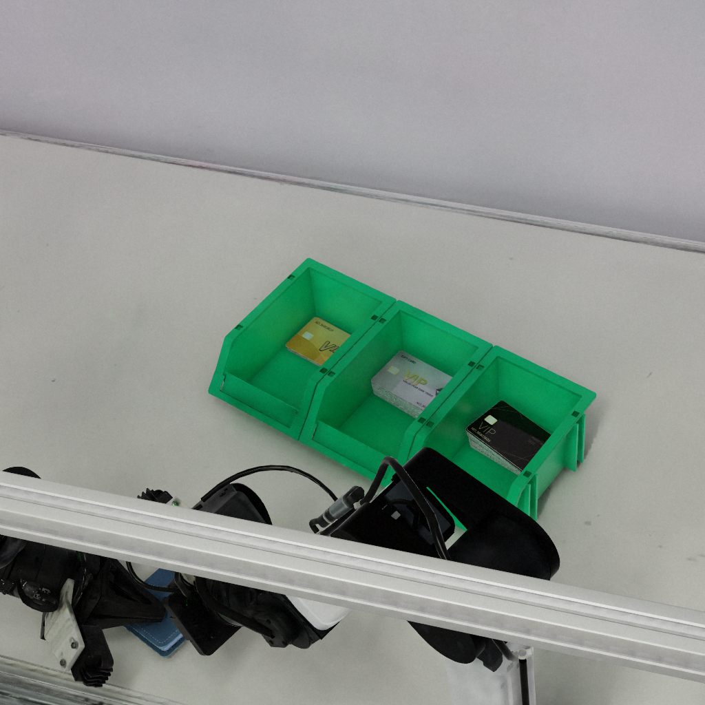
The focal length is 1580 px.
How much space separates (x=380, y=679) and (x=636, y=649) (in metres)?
0.877

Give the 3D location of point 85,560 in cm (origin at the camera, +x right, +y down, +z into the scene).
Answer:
(-23.9, 18.7, 141.2)

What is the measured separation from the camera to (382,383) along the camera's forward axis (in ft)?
5.452

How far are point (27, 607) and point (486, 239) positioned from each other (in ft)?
2.223

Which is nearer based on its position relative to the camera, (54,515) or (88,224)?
(54,515)

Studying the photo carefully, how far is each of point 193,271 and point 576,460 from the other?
1.717 feet

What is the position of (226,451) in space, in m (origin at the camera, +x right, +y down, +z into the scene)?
(-0.131, 0.103, 1.649)

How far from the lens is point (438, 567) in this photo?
2.050 feet

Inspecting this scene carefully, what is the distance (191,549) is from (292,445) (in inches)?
39.65

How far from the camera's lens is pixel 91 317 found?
5.902ft

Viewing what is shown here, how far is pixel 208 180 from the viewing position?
1.944 meters

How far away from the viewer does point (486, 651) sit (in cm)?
103.5

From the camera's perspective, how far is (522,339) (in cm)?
172.5

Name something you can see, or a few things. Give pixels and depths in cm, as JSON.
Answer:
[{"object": "green bin", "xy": [355, 427], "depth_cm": 165.4}]

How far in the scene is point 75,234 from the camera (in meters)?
1.896

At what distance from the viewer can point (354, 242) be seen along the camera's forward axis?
184.9cm

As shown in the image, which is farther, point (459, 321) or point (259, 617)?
point (459, 321)

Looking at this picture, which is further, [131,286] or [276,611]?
[131,286]
